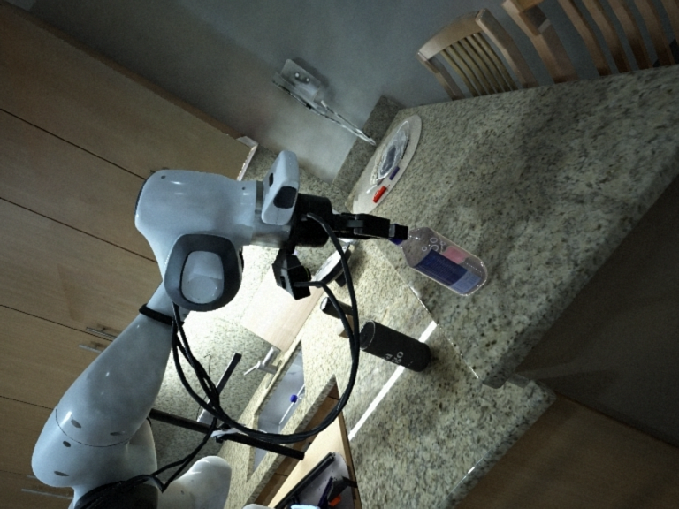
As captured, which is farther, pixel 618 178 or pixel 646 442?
pixel 646 442

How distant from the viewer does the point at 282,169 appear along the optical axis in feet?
1.23

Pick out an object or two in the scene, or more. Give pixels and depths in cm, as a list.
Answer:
- dark bottle (385, 338): 70.9 cm
- clear bottle (442, 256): 49.2 cm
- chair (426, 51): 123.0 cm

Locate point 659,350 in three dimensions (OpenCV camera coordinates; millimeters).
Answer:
(543, 162, 543)

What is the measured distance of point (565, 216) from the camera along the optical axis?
46.8 cm

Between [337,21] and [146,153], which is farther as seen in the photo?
[337,21]

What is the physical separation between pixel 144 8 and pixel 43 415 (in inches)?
69.30

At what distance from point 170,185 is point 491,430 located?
0.62 m

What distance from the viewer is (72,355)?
133.9 cm

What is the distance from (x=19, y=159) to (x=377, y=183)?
3.964ft

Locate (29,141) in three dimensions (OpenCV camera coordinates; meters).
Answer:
(-1.003, -0.365, 1.038)

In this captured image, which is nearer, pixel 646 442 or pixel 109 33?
pixel 646 442

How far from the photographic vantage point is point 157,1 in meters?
1.21

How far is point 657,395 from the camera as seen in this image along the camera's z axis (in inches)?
23.23

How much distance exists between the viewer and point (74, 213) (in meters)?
1.14

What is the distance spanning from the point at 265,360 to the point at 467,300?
136.7 cm

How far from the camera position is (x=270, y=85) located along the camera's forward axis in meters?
1.37

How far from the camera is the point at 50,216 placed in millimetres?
1129
